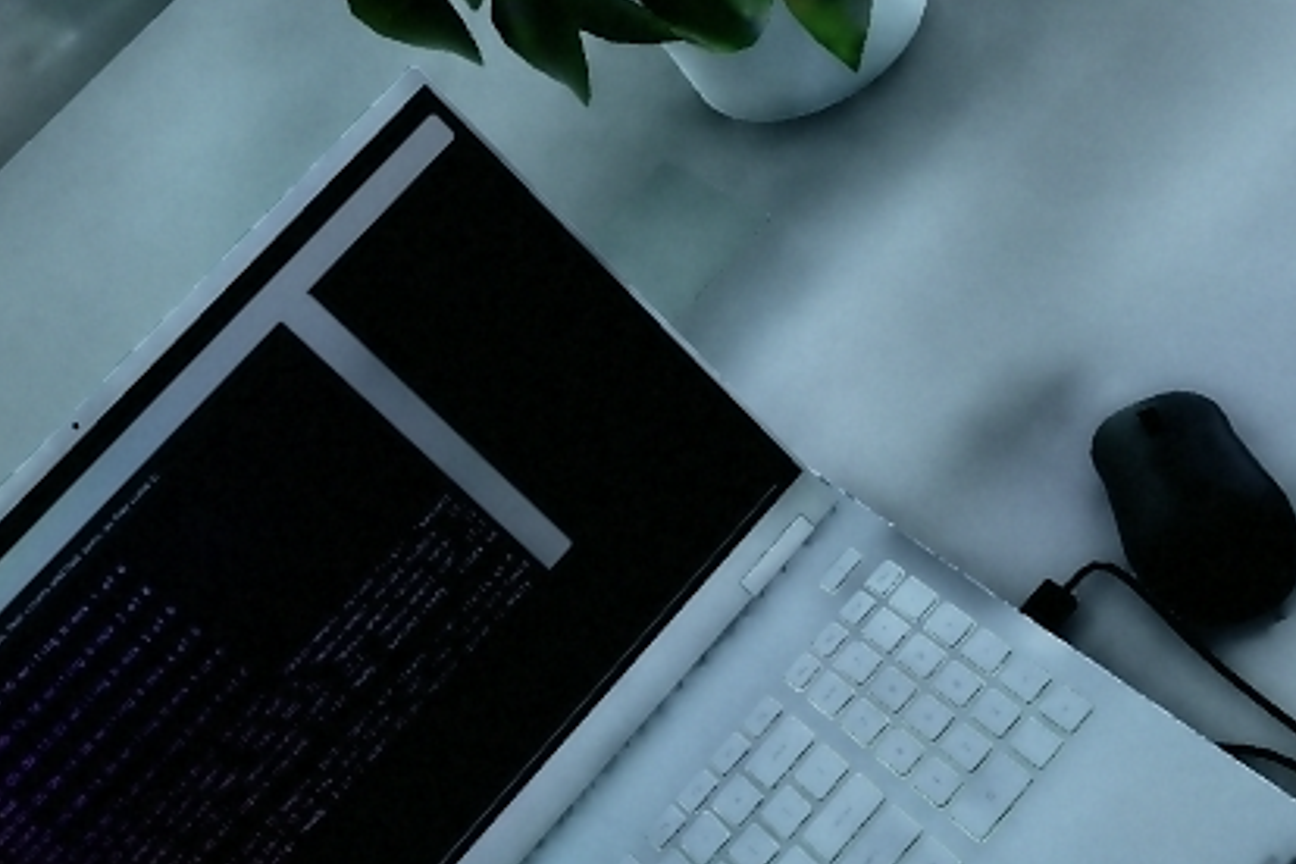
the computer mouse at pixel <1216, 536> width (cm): 6
